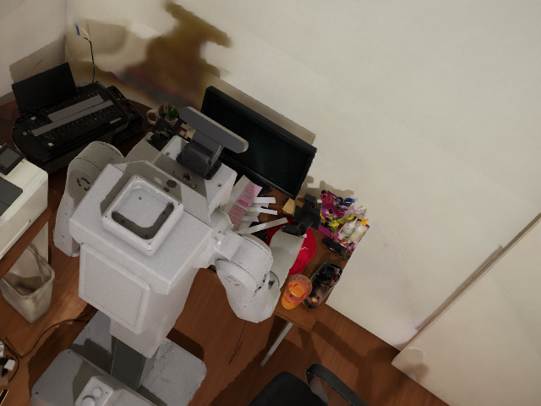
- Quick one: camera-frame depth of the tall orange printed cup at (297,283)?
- 2.54m
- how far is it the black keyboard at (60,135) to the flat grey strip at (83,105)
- 0.16m
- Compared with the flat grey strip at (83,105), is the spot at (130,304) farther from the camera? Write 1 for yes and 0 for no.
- 0
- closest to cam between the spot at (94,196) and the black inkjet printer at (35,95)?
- the spot at (94,196)
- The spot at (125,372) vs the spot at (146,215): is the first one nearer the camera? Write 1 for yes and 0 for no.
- 0
